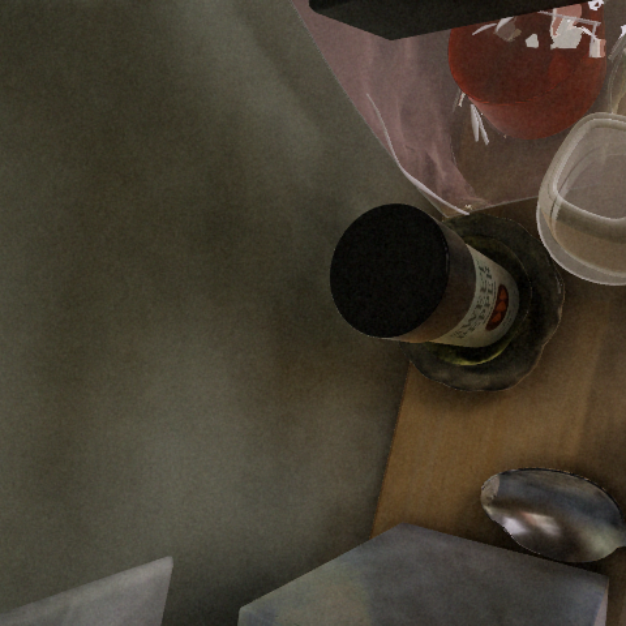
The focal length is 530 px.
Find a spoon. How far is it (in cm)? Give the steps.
Location: (515, 500)
Edge pixels: (569, 472), (569, 562)
Span in pixels = 562 − 472 = 90 px
Physical span ≈ 4.2 cm
Distance from the camera = focal length × physical span / span in pixels = 530 × 4.2 / 90 = 24.7 cm
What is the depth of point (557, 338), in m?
0.273
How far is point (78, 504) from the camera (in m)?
0.158
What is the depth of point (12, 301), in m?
0.134
